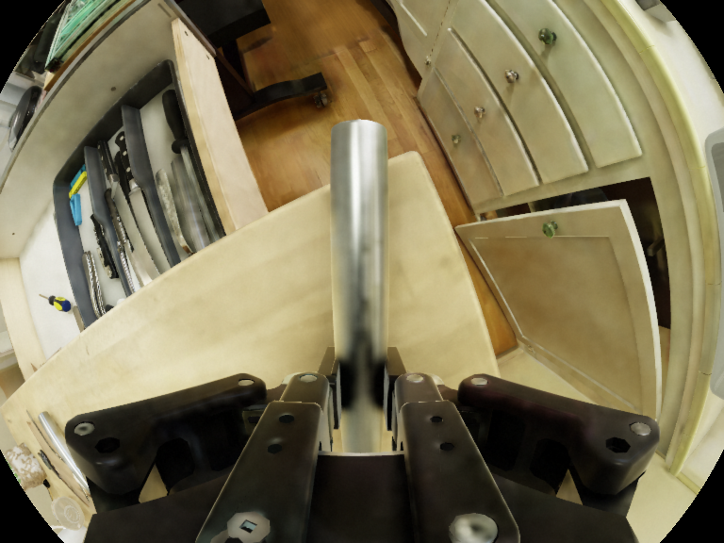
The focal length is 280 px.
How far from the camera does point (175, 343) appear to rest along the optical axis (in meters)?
0.136

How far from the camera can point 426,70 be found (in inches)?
29.25

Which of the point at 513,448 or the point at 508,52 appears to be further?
the point at 508,52

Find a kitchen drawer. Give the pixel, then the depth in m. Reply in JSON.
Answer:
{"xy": [515, 162], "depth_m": 0.574}

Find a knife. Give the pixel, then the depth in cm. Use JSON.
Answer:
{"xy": [111, 172], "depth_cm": 28.3}

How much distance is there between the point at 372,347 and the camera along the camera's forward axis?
95 millimetres

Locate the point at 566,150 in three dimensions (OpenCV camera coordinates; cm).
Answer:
(38.2, -22.6, 38.7)

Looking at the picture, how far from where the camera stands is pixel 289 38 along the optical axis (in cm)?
92.6

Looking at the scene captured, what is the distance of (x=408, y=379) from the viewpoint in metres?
0.076

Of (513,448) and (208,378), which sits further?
(208,378)

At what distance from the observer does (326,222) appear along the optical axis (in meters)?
0.128

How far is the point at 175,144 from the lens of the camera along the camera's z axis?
0.273 metres

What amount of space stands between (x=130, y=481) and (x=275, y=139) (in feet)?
3.758

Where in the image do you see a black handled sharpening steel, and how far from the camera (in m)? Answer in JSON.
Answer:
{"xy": [177, 129], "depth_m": 0.277}

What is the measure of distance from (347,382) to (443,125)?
0.976 meters

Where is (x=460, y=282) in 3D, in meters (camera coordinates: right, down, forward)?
(0.049, 0.005, 0.131)

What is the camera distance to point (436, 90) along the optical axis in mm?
745

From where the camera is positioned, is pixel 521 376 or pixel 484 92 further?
pixel 521 376

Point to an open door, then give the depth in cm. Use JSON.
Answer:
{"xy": [566, 285], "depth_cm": 49.2}

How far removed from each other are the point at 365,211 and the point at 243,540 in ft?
0.294

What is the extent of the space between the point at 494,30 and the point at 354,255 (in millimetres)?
610
